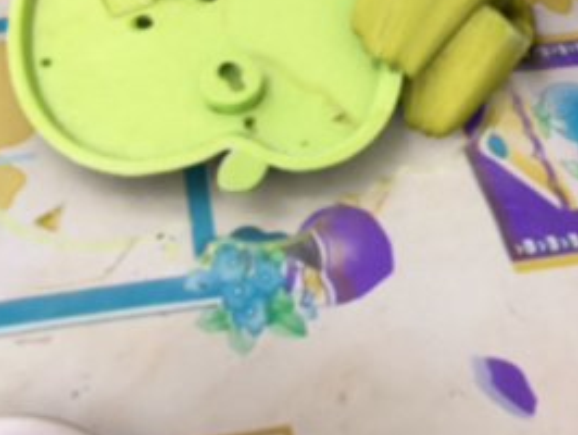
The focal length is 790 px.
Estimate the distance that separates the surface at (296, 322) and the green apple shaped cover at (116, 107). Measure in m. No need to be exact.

0.11 m

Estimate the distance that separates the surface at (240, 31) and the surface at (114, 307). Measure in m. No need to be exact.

0.13 m

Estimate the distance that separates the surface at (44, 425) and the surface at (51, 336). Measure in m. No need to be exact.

0.05 m

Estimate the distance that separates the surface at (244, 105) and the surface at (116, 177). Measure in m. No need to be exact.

0.06 m

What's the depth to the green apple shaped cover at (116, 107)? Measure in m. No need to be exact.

0.31 m

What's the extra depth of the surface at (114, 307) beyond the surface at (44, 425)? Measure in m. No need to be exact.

0.05 m

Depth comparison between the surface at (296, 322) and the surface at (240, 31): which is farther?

the surface at (240, 31)

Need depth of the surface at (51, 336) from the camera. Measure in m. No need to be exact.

0.28 m

